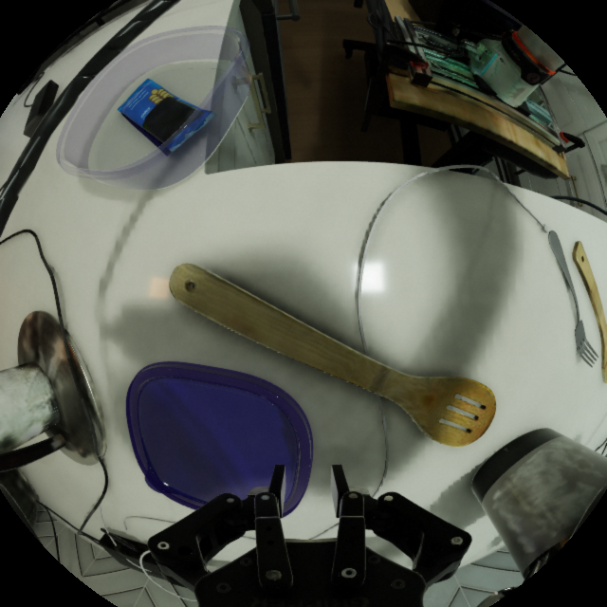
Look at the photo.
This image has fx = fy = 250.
Prompt: The purple plastic container seen at (x=85, y=142) — depth, in metres? Roughly is fine.
Response: The depth is 0.14 m.

Prompt: Could you estimate how far the white cable seen at (x=544, y=229) is from the camera, in metres? Roughly is fine.
Response: 0.15 m or so.

Prompt: distance from camera to the metal fork seen at (x=556, y=249), in metres? Roughly is fine.
Response: Its depth is about 0.16 m.

Prompt: How far back from the lens is the surface at (x=82, y=447), in metres? Roughly is fine.
Response: The depth is 0.17 m.

Prompt: In three-dimensional space, how far apart are the purple plastic container seen at (x=85, y=142) and the white cable seen at (x=544, y=229), in metres? Roughly is fine.
Response: approx 0.48 m

Prompt: Nearer to camera: the surface at (x=248, y=294), or the surface at (x=553, y=181)?
Response: The surface at (x=248, y=294), by the look of it.

Prompt: What is the depth value of the surface at (x=344, y=375), in metres? Roughly is fine.
Response: Approximately 0.16 m.

